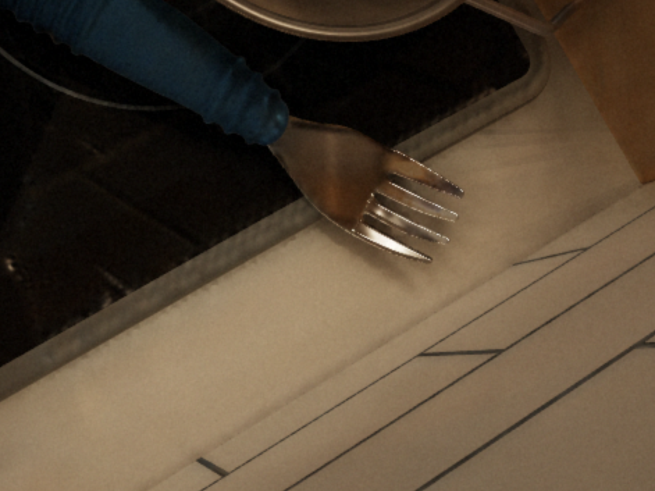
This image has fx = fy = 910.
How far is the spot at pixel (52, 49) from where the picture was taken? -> around 0.219 meters
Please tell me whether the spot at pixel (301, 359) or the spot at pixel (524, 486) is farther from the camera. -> the spot at pixel (301, 359)
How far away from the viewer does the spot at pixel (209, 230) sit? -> around 0.225 meters
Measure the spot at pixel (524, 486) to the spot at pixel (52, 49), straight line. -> around 0.163 meters
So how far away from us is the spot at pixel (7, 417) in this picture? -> around 0.208 meters
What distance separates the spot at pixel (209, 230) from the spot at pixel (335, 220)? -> around 0.033 meters
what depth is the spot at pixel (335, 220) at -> around 0.234 meters
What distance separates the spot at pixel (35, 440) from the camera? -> around 0.209 meters
